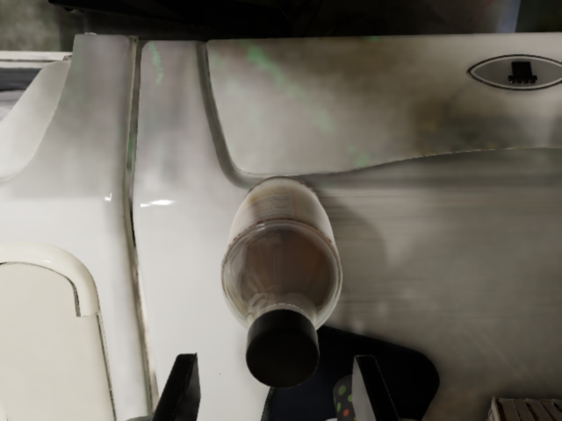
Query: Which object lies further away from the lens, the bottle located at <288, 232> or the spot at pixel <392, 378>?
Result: the spot at pixel <392, 378>
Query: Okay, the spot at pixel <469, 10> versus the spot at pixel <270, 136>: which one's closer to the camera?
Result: the spot at pixel <270, 136>
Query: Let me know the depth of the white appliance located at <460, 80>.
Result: 34.7 centimeters
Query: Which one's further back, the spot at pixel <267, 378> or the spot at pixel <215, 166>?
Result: the spot at pixel <215, 166>
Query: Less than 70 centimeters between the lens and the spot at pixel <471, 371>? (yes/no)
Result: yes
